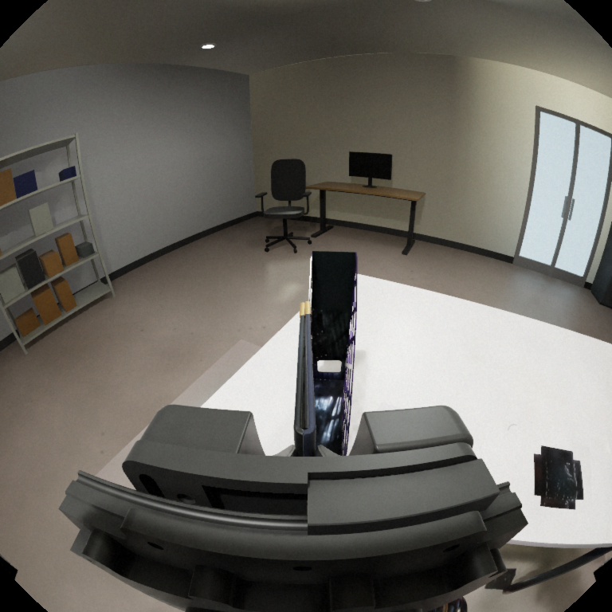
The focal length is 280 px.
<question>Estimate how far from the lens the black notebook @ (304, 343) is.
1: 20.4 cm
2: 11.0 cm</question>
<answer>1: 20.4 cm</answer>
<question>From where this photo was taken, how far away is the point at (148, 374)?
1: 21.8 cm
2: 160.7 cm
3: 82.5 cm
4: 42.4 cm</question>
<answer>2: 160.7 cm</answer>
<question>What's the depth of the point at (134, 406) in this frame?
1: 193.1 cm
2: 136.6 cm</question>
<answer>2: 136.6 cm</answer>
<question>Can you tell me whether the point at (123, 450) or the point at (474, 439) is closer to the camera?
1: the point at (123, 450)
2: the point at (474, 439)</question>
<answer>2: the point at (474, 439)</answer>
